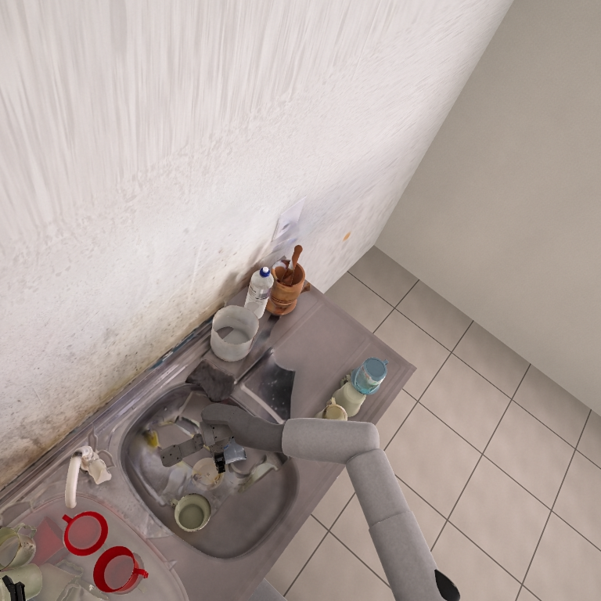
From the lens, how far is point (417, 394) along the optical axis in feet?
8.248

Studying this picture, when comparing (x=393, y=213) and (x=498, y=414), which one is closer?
(x=498, y=414)

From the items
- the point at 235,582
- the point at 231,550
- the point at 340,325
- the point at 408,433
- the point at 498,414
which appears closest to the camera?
the point at 235,582

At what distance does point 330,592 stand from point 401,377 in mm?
1037

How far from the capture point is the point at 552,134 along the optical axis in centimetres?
201.9

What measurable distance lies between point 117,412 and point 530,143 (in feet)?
6.401

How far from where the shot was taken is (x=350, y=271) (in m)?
2.863

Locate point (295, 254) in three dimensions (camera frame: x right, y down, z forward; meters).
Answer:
(-0.015, -0.136, 1.435)

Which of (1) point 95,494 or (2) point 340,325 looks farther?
(2) point 340,325

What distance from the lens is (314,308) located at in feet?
5.171

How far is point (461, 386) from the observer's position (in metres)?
2.604

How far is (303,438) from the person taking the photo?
97.8 centimetres

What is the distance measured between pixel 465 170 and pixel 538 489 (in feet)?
5.270

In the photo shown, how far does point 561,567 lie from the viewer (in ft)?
7.212

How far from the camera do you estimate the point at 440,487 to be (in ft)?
7.448

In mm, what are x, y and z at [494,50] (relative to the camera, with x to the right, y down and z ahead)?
(792, -1018, 1967)

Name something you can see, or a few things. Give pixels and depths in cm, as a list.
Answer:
- basin (164, 559): 110.2 cm
- green mug (195, 516): 125.9 cm
- tap spout (68, 494): 93.8 cm
- clear plastic bottle (260, 296): 139.4 cm
- red mug (102, 584): 104.1 cm

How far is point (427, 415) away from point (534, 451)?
59.5 cm
